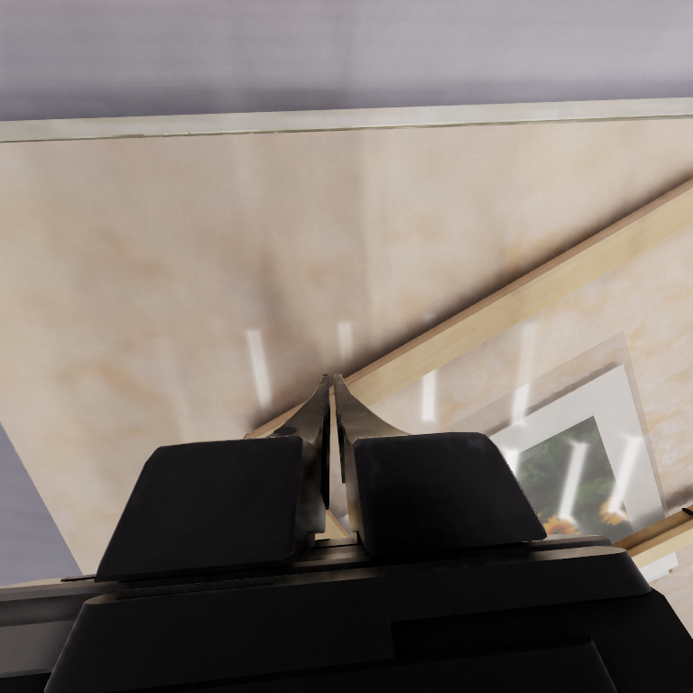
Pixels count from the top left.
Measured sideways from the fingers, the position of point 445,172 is 83 mm right.
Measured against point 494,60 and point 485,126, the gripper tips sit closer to point 485,126.
